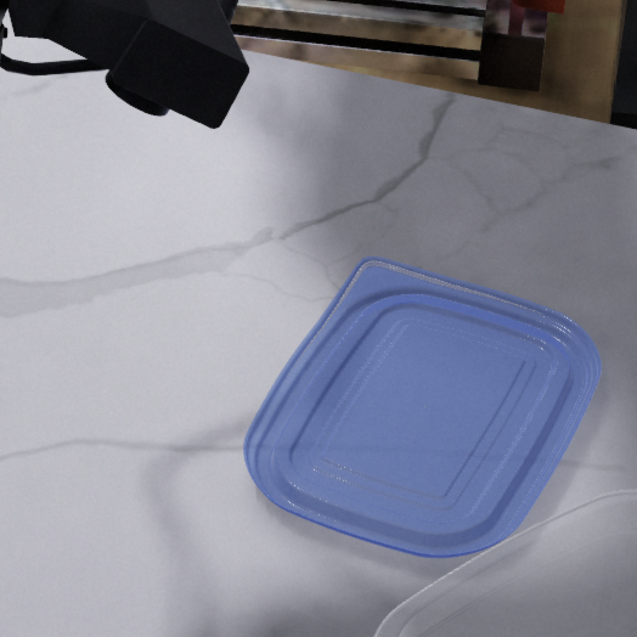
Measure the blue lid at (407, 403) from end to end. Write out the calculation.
Real size ≈ 12.3 cm
Edges: (296, 348), (551, 476)
Size in pixels = √((551 - 296)² + (476 - 348)²) = 285 px
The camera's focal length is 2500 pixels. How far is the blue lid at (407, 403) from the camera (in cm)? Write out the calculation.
Distance = focal length × real size / size in pixels = 2500 × 12.3 / 285 = 107.9 cm
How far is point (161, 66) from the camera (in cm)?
71.9
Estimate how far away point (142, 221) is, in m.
1.13
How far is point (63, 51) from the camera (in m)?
1.23
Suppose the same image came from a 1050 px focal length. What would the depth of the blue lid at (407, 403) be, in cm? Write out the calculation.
Distance = focal length × real size / size in pixels = 1050 × 12.3 / 285 = 45.3 cm
